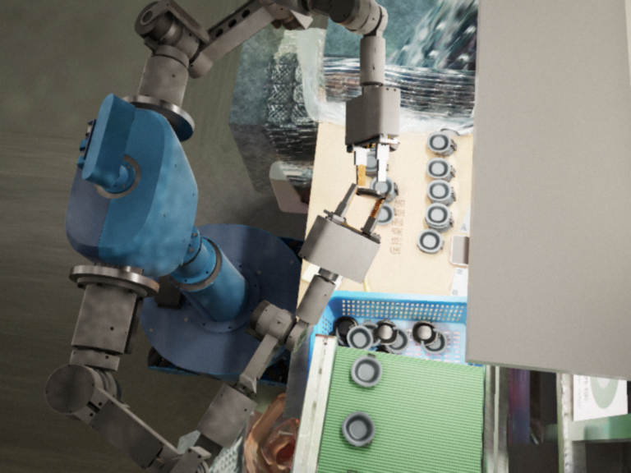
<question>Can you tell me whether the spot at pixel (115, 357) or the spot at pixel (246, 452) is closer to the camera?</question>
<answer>the spot at pixel (115, 357)</answer>
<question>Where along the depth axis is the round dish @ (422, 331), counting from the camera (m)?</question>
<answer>1.41 metres</answer>
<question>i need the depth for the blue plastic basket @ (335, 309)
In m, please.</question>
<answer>1.41 metres</answer>
